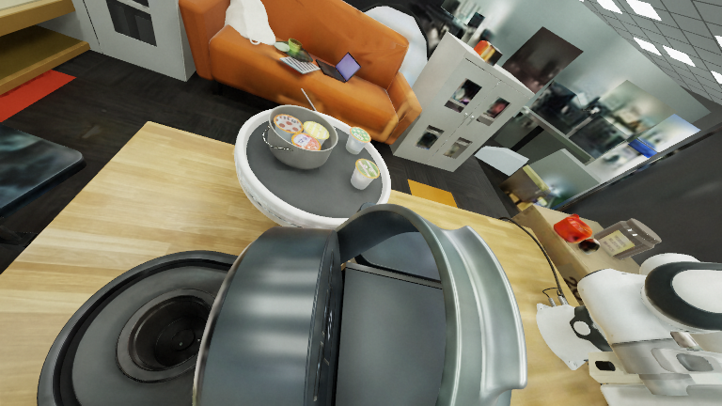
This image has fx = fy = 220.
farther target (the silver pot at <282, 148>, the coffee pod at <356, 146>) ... the coffee pod
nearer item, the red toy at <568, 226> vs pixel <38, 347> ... pixel <38, 347>
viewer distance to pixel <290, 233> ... 11 cm
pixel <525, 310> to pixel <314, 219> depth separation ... 40 cm
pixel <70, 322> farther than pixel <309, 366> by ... 6 cm
